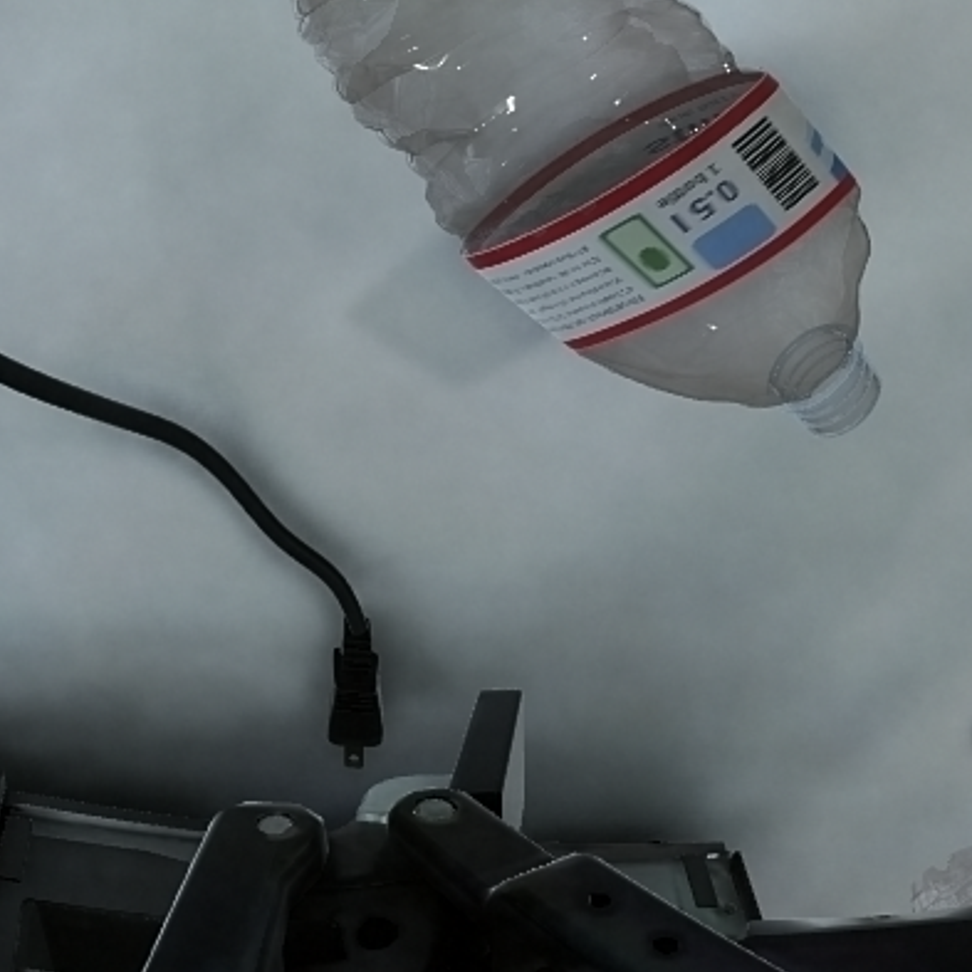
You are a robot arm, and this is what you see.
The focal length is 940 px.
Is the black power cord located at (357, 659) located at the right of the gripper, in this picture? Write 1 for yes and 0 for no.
0
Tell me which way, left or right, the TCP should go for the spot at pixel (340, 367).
Easy: left.
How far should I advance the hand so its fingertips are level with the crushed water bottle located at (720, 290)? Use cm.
That'd be 6.0 centimetres.
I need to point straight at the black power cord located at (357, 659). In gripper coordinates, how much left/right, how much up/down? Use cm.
The in-plane displacement from the gripper axis to the black power cord located at (357, 659) amounts to 10.7 centimetres left and 3.4 centimetres down.
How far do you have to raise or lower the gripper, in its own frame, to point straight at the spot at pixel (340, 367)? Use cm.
For the arm to point straight at the spot at pixel (340, 367), its up/down shift in gripper coordinates is 5.7 centimetres up.
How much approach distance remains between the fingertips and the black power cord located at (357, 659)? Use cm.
Looks like 11.4 centimetres.
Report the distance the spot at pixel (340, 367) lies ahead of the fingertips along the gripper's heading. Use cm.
I'd say 9.6 centimetres.
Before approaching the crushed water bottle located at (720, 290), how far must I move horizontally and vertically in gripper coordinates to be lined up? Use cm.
Move the gripper 0.3 centimetres left and 7.6 centimetres up.
